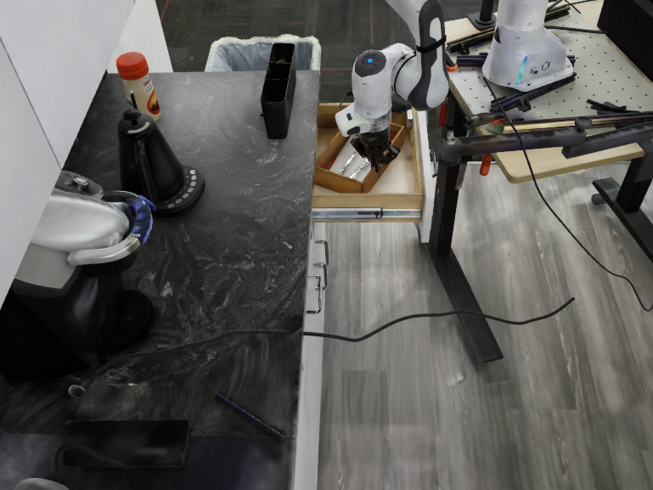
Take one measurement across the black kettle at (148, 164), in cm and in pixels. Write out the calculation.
True size ≈ 12.7 cm
Edge pixels: (119, 172), (176, 157)
Size in the image = √((176 − 119)² + (172 − 157)²) = 59 px
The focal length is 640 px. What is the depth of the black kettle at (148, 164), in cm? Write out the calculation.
Distance = focal length × true size ÷ size in the image = 640 × 12.7 ÷ 59 = 137.8 cm
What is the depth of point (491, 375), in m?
2.13
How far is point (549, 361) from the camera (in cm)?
216.1
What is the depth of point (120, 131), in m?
1.34
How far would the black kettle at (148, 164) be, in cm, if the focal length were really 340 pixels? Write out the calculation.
Distance = focal length × true size ÷ size in the image = 340 × 12.7 ÷ 59 = 73.2 cm
